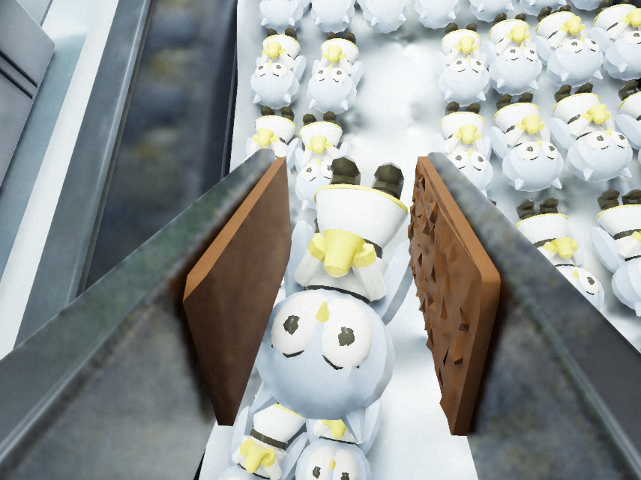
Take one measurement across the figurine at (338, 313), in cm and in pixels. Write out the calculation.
Real size ≈ 5.9 cm
Endpoints: (310, 419), (379, 165)
Size in the image = √((379 - 310)² + (419 - 165)²) = 263 px
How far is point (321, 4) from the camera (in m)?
0.235
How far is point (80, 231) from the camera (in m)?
0.120
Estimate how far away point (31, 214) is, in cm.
32.0
